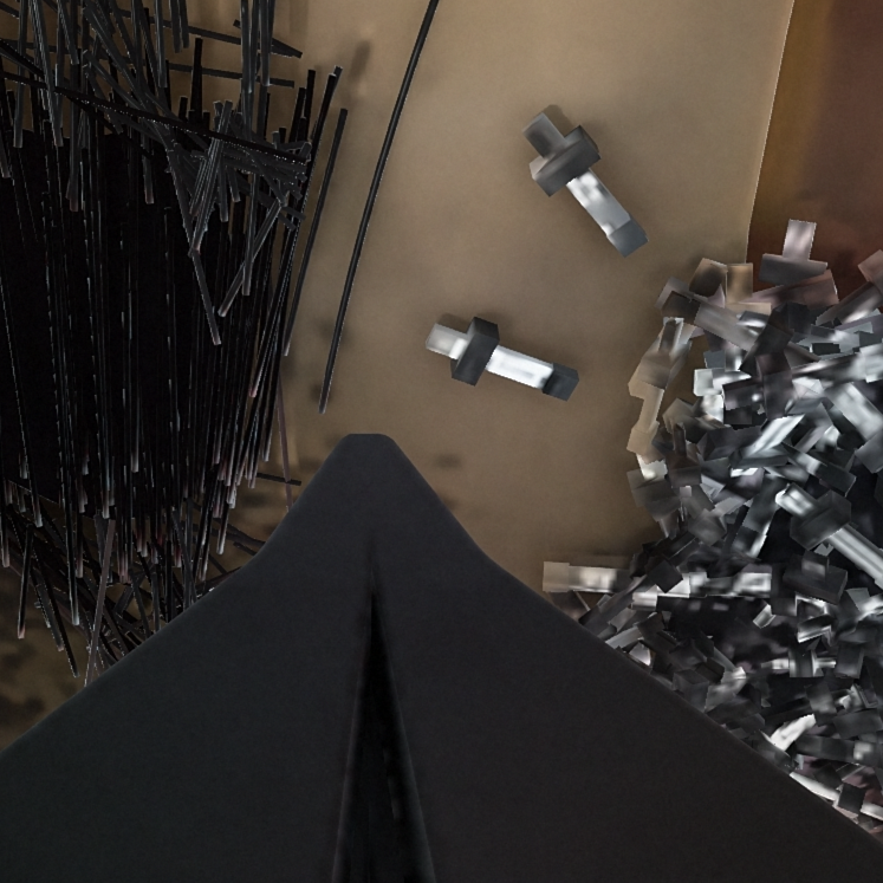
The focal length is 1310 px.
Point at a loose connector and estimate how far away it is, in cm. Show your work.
Location: (541, 375)
Edge pixels: (429, 334), (574, 387)
Size in pixels = sqrt((574 - 429)**2 + (387 - 334)**2) = 154 px
Real size ~ 2.0 cm
Distance from the camera = focal length * real size / size in pixels = 1310 * 2.0 / 154 = 17.0 cm
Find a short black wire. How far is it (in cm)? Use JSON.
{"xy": [407, 85], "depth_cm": 14.4}
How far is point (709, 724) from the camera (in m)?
0.060
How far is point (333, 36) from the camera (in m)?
0.142
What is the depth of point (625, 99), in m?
0.146
